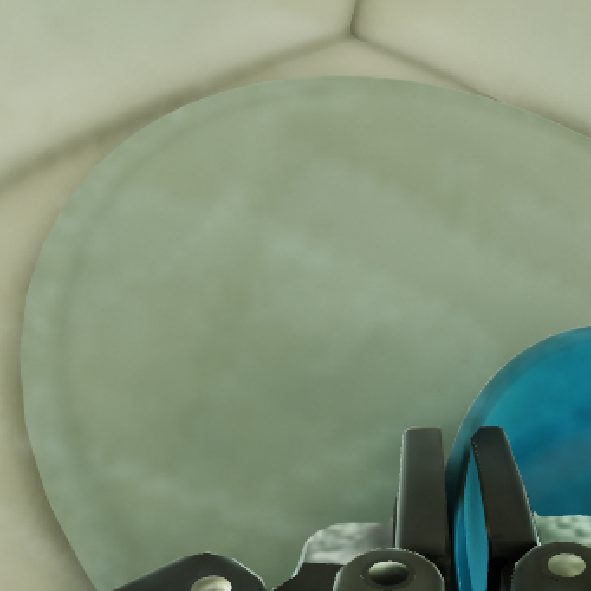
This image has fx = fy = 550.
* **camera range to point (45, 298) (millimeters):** 150
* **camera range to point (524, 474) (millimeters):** 120
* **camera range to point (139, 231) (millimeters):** 178
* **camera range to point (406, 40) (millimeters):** 331
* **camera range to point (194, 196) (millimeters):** 194
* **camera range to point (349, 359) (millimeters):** 152
